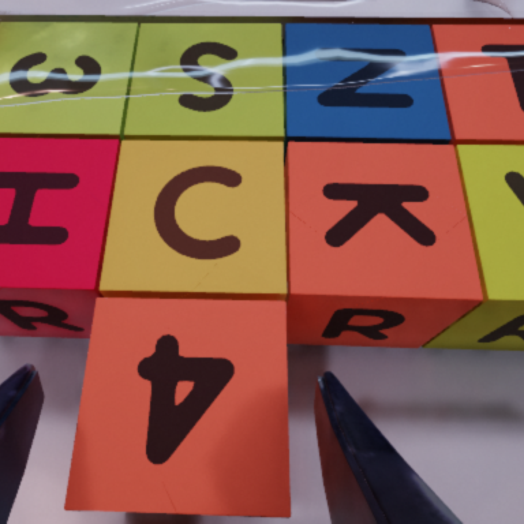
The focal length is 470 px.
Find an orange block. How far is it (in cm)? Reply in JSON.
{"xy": [156, 380], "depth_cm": 11.4}
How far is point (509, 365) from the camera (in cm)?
16.3
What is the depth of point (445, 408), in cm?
15.7
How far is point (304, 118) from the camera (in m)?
0.146
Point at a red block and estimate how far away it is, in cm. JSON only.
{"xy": [44, 277], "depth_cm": 12.6}
